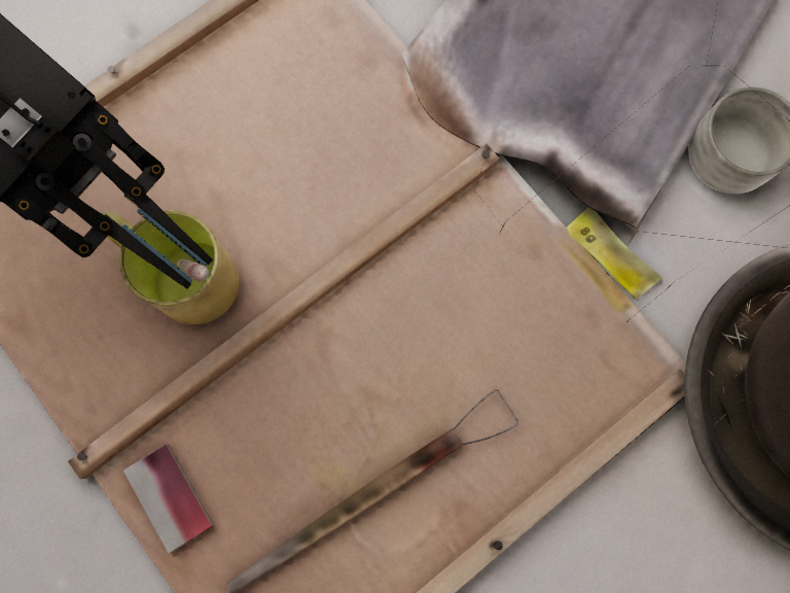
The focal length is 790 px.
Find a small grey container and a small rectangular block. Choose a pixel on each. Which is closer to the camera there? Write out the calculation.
Small grey container: at (724, 148), depth ≈ 74.9 cm
Small rectangular block: at (160, 465), depth ≈ 67.9 cm
Depths: 67.9 < 74.9
Answer: small rectangular block
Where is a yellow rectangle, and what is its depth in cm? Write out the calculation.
Position in the image: (599, 232)
Opposite edges: (577, 218), (648, 288)
Apparent span = √((648 − 577)² + (288 − 218)²) = 100 px
True span ≈ 9.1 cm
Depth = focal length × true span / apparent span = 790 × 9.1 / 100 = 71.9 cm
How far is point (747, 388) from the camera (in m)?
0.663
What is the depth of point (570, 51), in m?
0.760
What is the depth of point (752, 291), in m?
0.697
